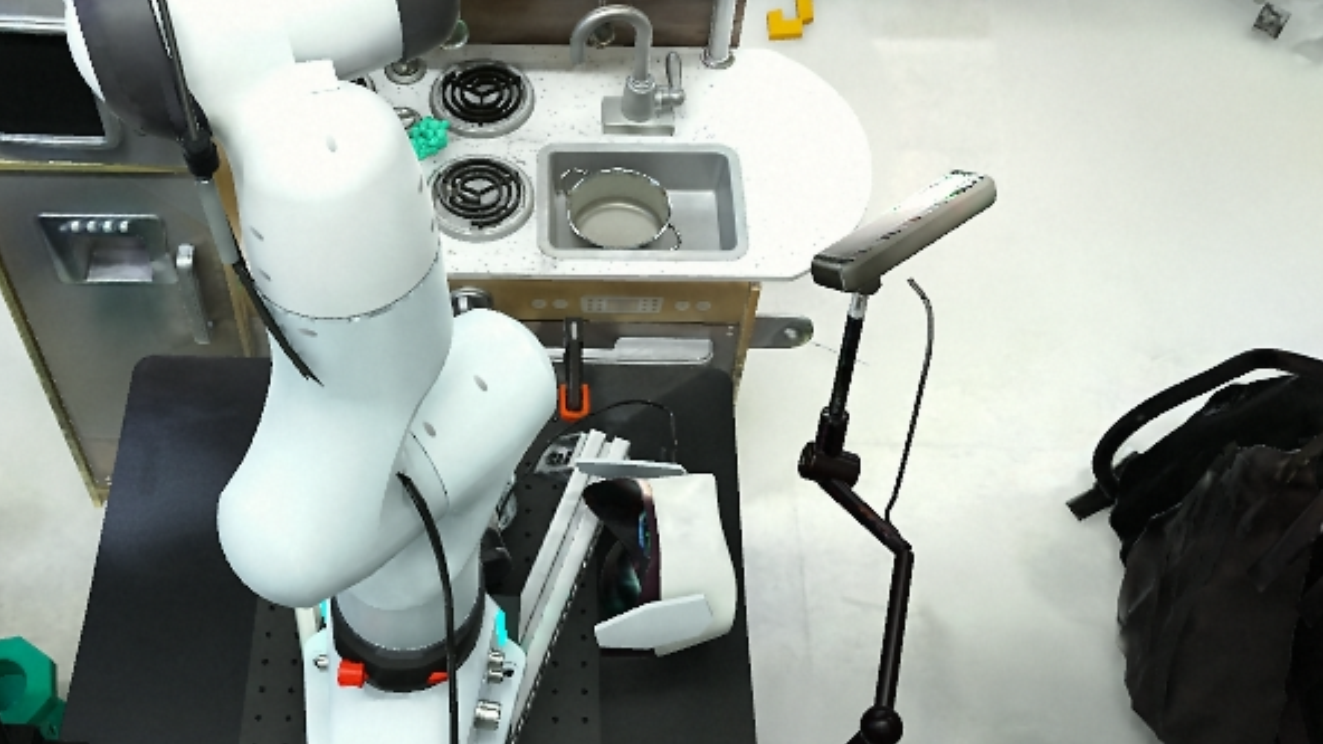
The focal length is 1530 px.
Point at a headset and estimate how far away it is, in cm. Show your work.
Pixel: (689, 597)
Edges: (648, 462), (670, 652)
Span in pixels = sqrt((670 - 648)**2 + (652 - 462)**2) = 191 px
Physical span ~ 16.2 cm
Depth = focal length * physical span / span in pixels = 1530 * 16.2 / 191 = 129.8 cm
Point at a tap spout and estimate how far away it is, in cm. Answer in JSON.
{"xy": [611, 14], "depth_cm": 178.8}
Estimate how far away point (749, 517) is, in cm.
224.3
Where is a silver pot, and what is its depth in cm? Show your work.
Pixel: (624, 193)
Edges: (565, 208), (672, 208)
Span in pixels = 672 - 565 = 107 px
Physical span ~ 13.2 cm
Depth = focal length * physical span / span in pixels = 1530 * 13.2 / 107 = 188.7 cm
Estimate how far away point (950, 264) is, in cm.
254.9
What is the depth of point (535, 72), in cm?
199.3
